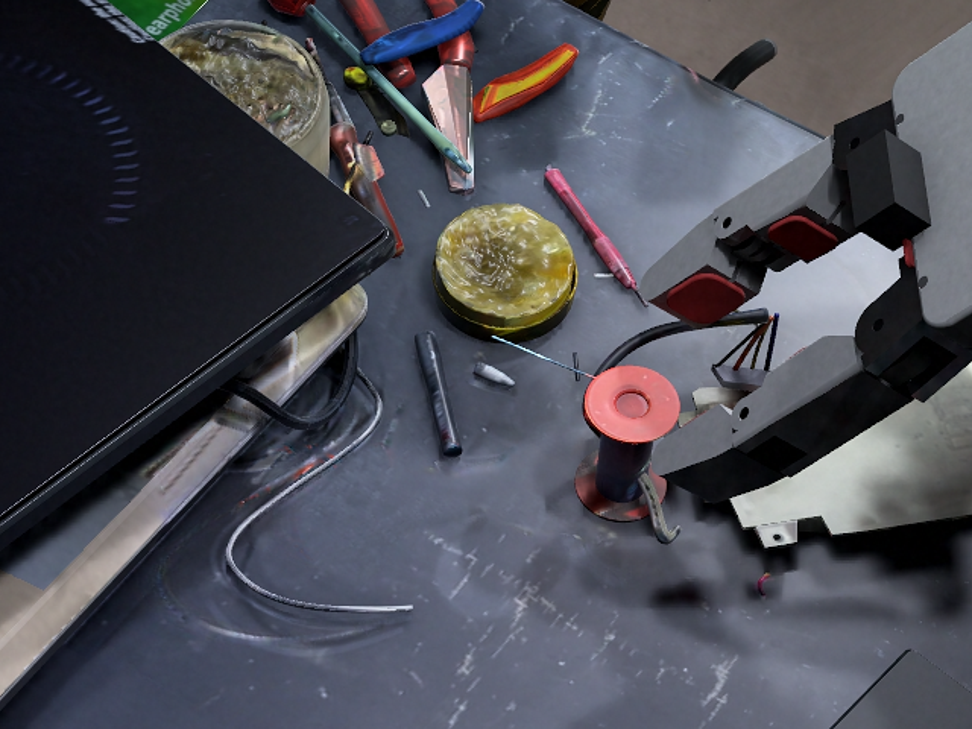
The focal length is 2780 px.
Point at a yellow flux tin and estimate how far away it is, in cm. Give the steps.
Position in the image: (495, 248)
Edges: (431, 274), (577, 274)
Span in the image = 577 - 431 = 146 px
True span: about 7.5 cm
Distance from the camera = focal length * true span / span in the image = 2780 * 7.5 / 146 = 142.8 cm
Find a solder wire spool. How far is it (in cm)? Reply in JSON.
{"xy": [641, 395], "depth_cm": 129.3}
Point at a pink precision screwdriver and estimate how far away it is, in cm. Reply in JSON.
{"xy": [568, 196], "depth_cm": 144.2}
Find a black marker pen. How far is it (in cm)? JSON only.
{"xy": [427, 343], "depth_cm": 137.5}
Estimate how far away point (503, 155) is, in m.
1.466
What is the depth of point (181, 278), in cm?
124.6
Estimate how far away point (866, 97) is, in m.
2.686
